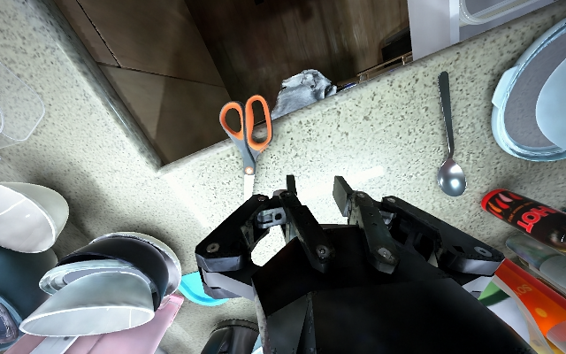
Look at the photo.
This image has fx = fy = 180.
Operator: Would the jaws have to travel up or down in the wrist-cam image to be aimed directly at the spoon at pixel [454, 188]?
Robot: down
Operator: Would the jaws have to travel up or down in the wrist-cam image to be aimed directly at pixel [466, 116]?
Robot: up
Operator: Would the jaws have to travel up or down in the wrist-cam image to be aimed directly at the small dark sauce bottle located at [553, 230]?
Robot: down
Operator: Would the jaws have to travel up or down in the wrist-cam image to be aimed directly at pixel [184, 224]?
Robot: down
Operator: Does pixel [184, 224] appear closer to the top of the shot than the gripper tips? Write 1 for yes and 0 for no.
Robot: 0
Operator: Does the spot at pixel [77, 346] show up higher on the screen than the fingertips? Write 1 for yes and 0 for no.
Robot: 0
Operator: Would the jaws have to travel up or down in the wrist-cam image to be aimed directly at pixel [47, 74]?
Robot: up
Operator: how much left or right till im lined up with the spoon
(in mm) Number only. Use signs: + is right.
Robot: 248
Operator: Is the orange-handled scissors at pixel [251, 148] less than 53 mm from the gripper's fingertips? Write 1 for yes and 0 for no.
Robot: 0
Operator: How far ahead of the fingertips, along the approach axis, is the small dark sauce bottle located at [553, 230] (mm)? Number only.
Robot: 24
